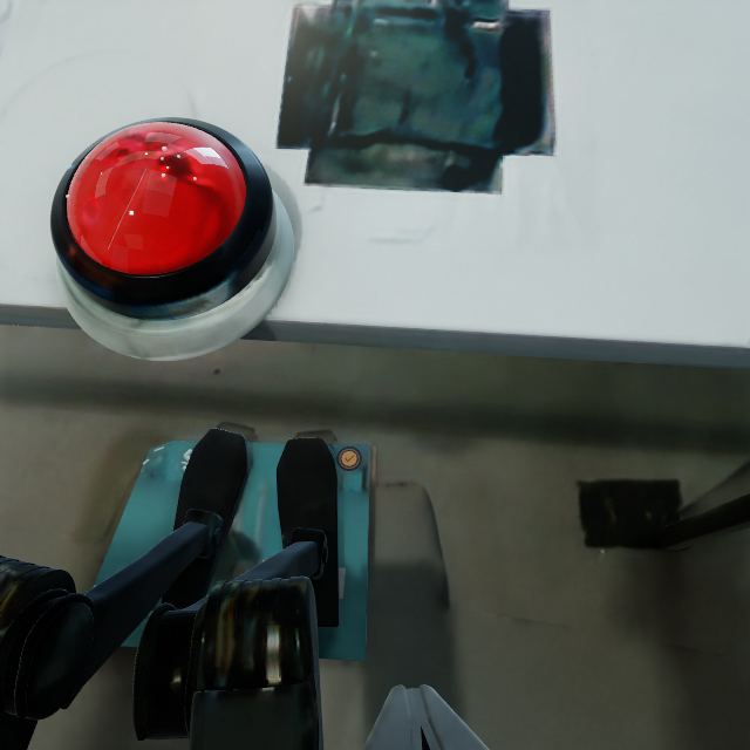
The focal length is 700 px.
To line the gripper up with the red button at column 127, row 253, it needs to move eleven centimetres to the left.
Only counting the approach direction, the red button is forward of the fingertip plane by twenty-two centimetres.
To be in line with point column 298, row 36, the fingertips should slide five centimetres to the left.
